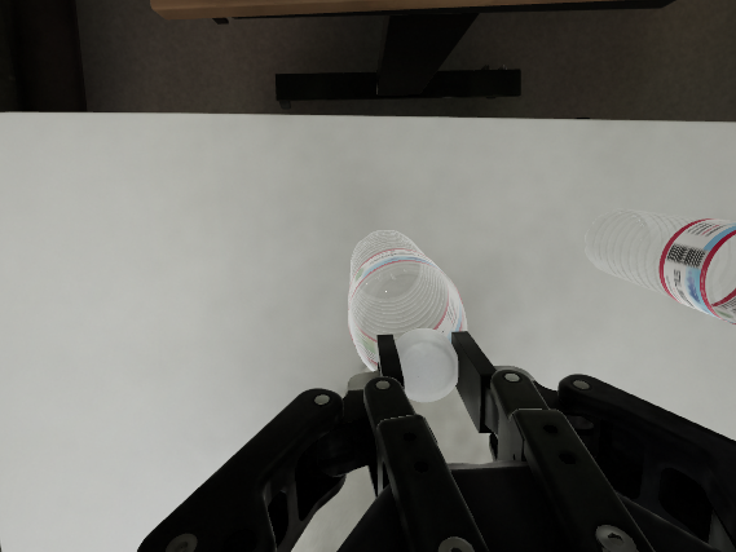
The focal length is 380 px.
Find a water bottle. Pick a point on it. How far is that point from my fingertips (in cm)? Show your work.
Where the fingertips would meet: at (421, 354), depth ~ 16.2 cm
Water bottle: at (709, 251), depth ~ 23.4 cm
Ahead = object depth - fingertip depth = 23.4 - 16.2 = 7.2 cm
Right of the fingertips ~ 18.8 cm
Down from the fingertips ~ -4.2 cm
Total distance = sqrt(ahead**2 + right**2 + down**2) = sqrt(7.2**2 + 18.8**2 + (-4.2)**2) = 20.6 cm
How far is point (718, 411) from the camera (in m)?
0.403
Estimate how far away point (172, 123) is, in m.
0.341
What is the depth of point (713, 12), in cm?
103.0
